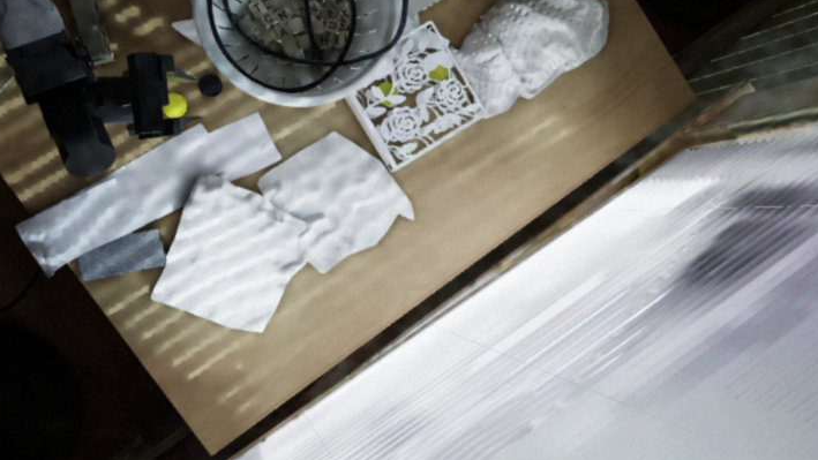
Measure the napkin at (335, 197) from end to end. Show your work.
Real size: about 16.6 cm
Endpoints: (303, 149), (369, 247)
Size in the image = sqrt((369 - 303)^2 + (247 - 149)^2) = 118 px
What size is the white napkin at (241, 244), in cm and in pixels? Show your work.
Real size: about 18.4 cm
Endpoints: (213, 321), (260, 195)
Size in the image = sqrt((260 - 213)^2 + (321 - 195)^2) = 134 px
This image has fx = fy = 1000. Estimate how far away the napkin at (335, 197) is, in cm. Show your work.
Distance from the camera = focal length * real size / size in the image = 1000 * 16.6 / 118 = 140.7 cm
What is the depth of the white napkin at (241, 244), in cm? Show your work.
Distance from the camera = focal length * real size / size in the image = 1000 * 18.4 / 134 = 137.3 cm
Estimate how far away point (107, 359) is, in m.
2.017
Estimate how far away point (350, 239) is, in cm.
140.1
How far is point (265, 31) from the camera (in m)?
1.356
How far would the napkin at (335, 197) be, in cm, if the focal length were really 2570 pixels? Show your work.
Distance from the camera = focal length * real size / size in the image = 2570 * 16.6 / 118 = 361.5 cm
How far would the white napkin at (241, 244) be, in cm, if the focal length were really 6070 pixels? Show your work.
Distance from the camera = focal length * real size / size in the image = 6070 * 18.4 / 134 = 833.5 cm
